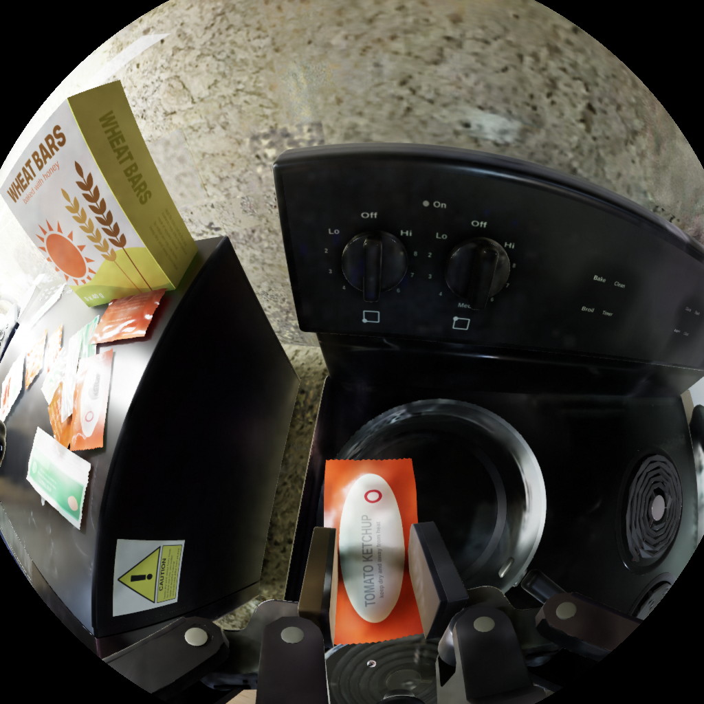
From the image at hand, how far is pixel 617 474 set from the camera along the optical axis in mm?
240

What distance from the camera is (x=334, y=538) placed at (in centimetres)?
6.8

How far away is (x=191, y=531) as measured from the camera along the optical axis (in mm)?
157

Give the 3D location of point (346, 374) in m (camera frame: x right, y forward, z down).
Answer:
(-0.008, 0.356, 0.029)

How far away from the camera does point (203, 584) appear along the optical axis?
0.15m

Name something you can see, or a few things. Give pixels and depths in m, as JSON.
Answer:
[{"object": "stove knob", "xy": [377, 273], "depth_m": 0.165}, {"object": "sachet", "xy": [133, 312], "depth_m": 0.156}]

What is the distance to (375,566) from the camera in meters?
0.07

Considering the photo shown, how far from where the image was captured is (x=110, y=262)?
137 millimetres

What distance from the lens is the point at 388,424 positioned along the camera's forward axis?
26.1 centimetres

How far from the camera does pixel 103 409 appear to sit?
0.12 metres

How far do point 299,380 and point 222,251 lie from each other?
257mm

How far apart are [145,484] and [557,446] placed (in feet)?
1.46

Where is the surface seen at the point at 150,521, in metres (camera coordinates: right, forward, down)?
(-0.130, 0.118, 0.109)

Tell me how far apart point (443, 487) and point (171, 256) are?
34.0 cm

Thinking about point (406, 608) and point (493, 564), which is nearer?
point (406, 608)

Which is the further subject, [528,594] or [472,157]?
[528,594]

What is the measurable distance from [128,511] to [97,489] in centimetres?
2.3

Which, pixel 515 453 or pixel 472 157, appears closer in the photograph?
pixel 472 157
